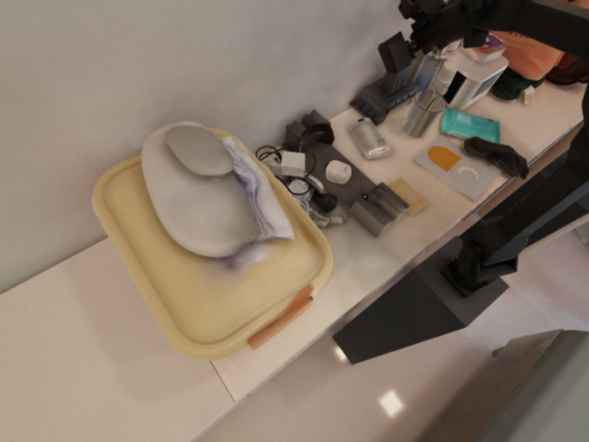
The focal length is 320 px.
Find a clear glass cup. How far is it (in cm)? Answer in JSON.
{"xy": [413, 123], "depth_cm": 78.1}
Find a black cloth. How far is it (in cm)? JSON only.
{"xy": [499, 154], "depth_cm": 77.0}
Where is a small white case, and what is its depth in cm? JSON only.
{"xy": [337, 171], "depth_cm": 72.0}
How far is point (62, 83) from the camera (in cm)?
39.2
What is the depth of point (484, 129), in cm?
83.2
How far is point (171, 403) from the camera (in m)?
0.506
